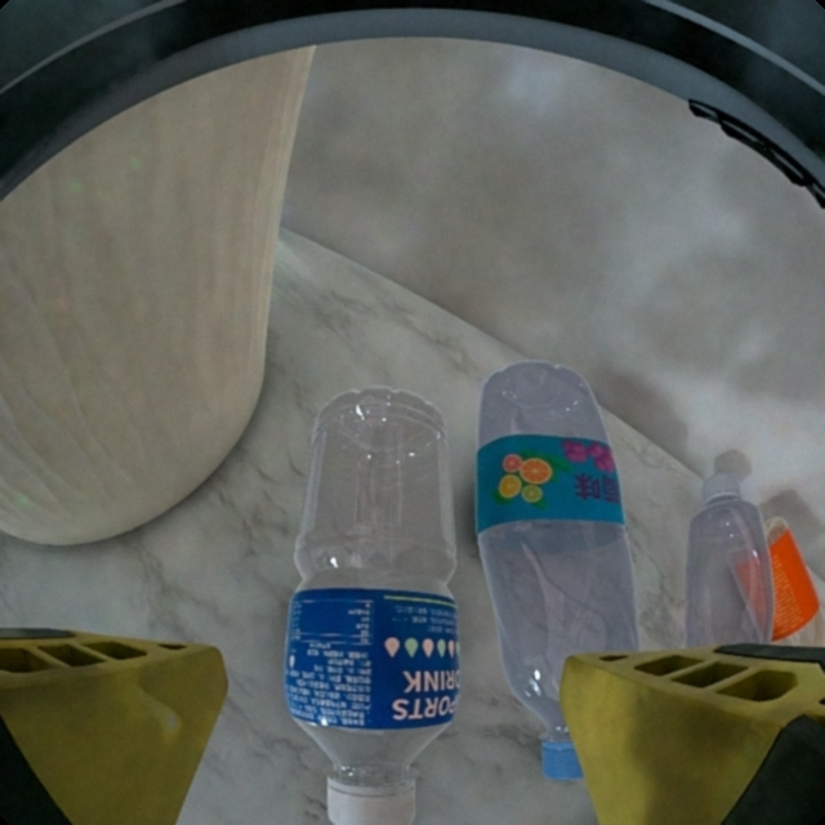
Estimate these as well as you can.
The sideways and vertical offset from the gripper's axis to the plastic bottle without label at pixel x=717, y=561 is 20 centimeters to the right and 3 centimeters down.
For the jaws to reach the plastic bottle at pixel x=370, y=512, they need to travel 1 centimeter to the left, 3 centimeters up and 6 centimeters forward.
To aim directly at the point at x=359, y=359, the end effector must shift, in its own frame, up.
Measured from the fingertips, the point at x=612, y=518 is 14 centimeters away.
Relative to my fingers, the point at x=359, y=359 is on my left.
